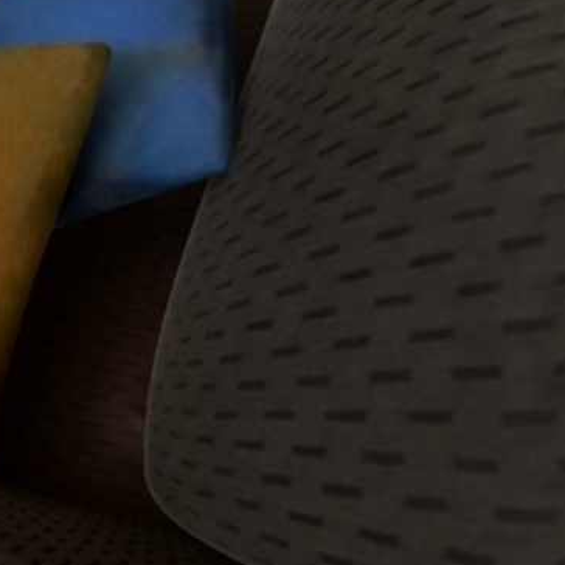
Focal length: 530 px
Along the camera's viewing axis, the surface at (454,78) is 127 mm out.
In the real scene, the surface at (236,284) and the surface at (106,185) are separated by 93 mm, point to point.
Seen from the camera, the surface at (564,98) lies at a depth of 101 mm.
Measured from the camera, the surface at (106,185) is 227 mm away.
